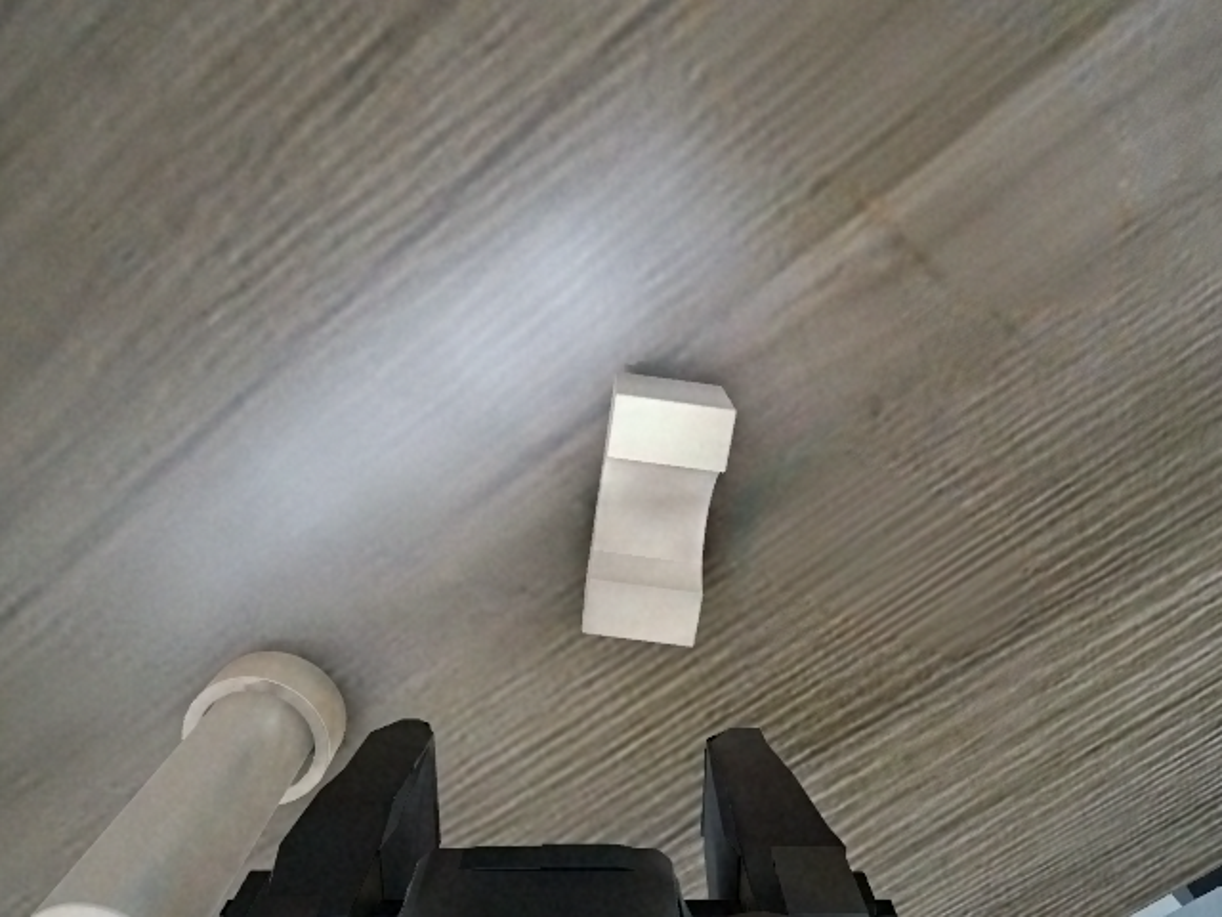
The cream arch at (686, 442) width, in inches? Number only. 1.1
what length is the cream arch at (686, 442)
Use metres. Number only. 0.065
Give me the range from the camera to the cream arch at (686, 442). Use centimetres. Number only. 18.9
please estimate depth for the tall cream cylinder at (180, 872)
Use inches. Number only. 6.5
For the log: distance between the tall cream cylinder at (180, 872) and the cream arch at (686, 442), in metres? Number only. 0.139
